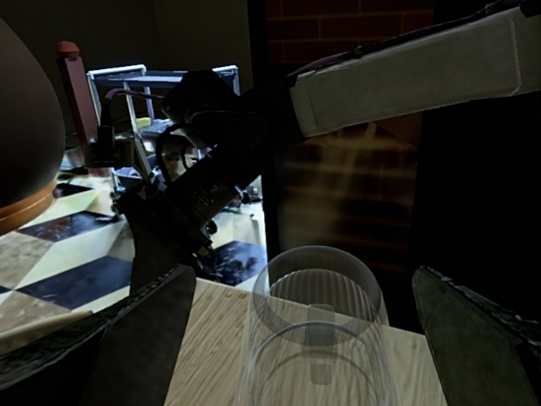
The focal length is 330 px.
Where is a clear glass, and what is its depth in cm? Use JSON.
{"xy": [312, 358], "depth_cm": 12.4}
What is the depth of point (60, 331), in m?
0.07
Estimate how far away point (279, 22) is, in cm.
104.3
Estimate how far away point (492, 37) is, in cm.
21.2
